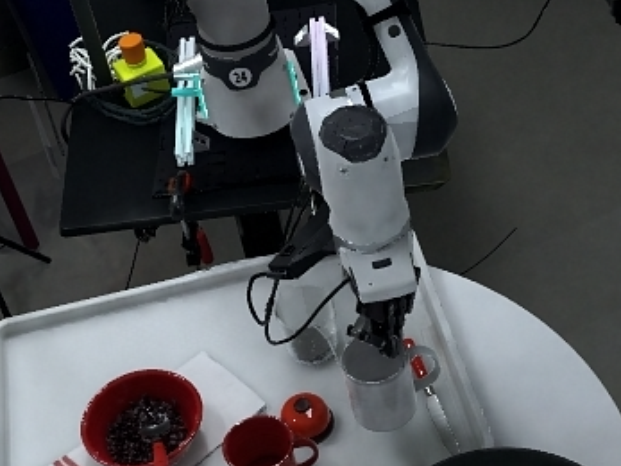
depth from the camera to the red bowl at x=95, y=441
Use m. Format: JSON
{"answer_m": 1.66}

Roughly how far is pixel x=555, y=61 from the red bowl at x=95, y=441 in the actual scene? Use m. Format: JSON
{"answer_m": 2.04}

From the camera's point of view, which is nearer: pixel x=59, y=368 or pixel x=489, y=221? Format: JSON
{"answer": "pixel x=59, y=368"}

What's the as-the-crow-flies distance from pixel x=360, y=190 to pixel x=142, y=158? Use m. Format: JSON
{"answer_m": 0.79}

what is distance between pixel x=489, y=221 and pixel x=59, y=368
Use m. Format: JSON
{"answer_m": 1.39}

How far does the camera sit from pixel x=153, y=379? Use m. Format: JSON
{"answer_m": 1.71}

